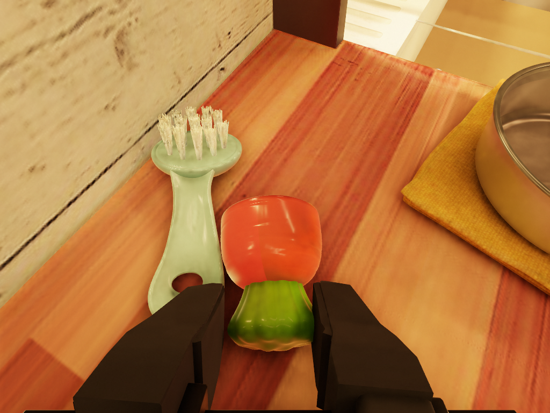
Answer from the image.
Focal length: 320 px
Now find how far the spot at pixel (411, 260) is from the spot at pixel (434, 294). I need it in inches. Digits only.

0.6

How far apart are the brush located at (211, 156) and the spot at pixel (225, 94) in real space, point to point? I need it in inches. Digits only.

2.5

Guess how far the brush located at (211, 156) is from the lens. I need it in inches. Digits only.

5.5

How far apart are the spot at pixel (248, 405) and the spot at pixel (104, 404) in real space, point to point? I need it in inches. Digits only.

2.7

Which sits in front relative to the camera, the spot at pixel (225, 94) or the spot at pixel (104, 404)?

spot at pixel (104, 404)

